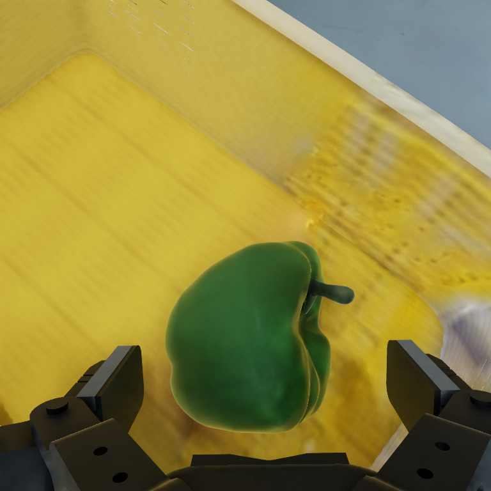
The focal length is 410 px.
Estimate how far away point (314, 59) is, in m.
0.18
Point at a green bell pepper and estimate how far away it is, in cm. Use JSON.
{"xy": [224, 356], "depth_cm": 13.3}
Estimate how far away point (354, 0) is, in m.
1.69
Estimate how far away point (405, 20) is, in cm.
165.2
